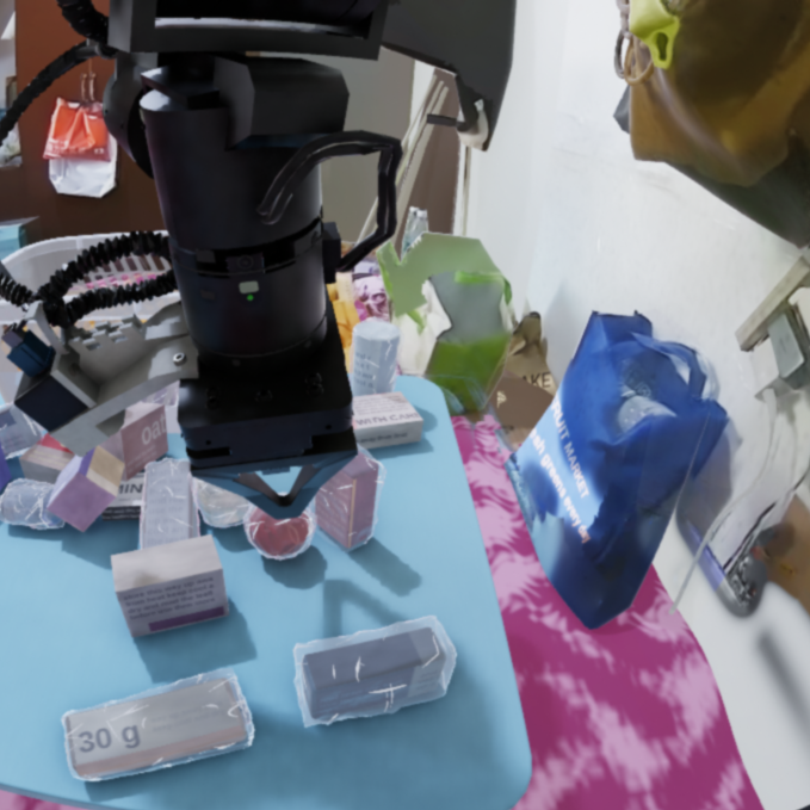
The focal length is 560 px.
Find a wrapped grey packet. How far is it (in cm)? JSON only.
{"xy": [142, 718], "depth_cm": 22.9}
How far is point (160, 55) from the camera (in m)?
0.161
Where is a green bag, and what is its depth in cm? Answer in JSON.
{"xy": [469, 317], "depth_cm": 89.1}
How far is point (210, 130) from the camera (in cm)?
13.7
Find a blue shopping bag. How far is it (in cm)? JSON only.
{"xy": [625, 399], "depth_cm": 62.4}
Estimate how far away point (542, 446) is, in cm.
76.5
